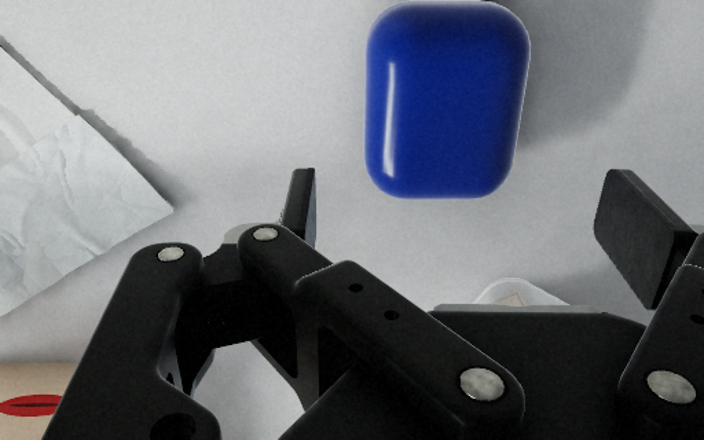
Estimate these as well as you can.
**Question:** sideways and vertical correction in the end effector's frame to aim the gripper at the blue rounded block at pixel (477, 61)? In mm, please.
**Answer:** 19 right, 19 up

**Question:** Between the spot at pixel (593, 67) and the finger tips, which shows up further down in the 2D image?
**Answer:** the finger tips

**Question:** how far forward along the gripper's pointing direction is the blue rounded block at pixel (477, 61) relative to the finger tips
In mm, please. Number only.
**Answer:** 70

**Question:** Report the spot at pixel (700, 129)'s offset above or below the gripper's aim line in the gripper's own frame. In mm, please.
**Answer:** 29 down

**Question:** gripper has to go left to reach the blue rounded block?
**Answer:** no

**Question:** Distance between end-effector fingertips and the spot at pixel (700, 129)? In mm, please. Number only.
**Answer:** 196

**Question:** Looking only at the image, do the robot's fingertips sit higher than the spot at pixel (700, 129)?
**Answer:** no

